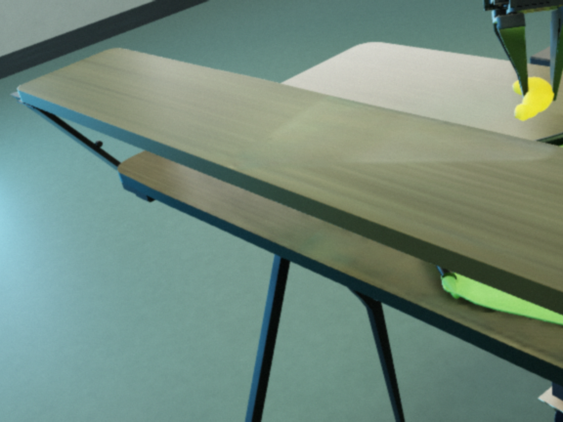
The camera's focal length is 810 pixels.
Q: Can you tell how far the yellow banana at (534, 101) is from the camera?
1. 1009 mm 2. 709 mm
A: 2
Q: Which sits closer to the camera, point (461, 149) or point (399, 107), in this frame?
1. point (399, 107) 2. point (461, 149)
A: 2
Q: Between the yellow banana at (534, 101) and point (205, 75), how far is it?
1. 177 mm 2. 291 mm
A: 2
Q: Estimate depth: point (205, 75).
1. 194 mm 2. 379 mm 3. 99 mm 4. 743 mm
A: 4
Q: depth of point (370, 200)
1. 344 mm 2. 486 mm
A: 2
